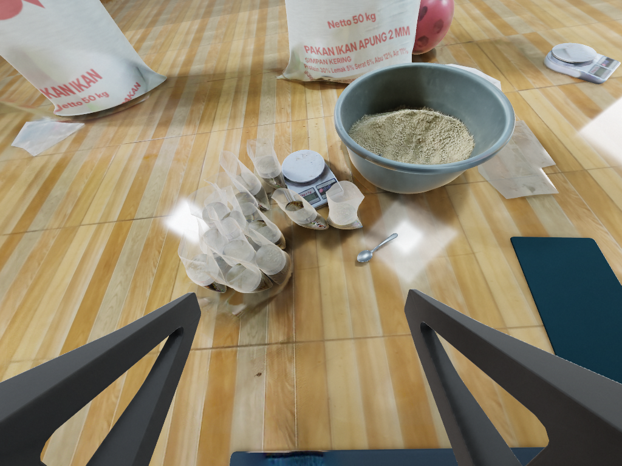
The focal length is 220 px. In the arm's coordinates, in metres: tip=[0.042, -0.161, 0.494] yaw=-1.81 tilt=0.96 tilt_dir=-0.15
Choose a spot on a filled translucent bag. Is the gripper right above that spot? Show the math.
Filled translucent bag: pixel (256, 283)
Going straight down, the gripper lands at: (330, 339)
Offset right in the image ~ -0.149 m
Offset up in the image ~ 0.108 m
Image right, in the arm's axes = (cos(yaw), sin(yaw)) = (cos(-1.81), sin(-1.81)) = (-0.237, -0.972)
Image up, in the arm's axes = (-sin(yaw), cos(yaw)) = (0.972, -0.237)
Move = offset right * image right + offset up * image up = -0.149 * (-0.237, -0.972) + 0.108 * (0.972, -0.237) = (0.140, 0.119) m
Target = tip + move = (0.042, -0.161) + (0.140, 0.119) = (0.182, -0.042) m
Distance to move = sqrt(0.140**2 + 0.119**2) = 0.184 m
Lined up (within 0.02 m)? 0.184 >= 0.02, so no
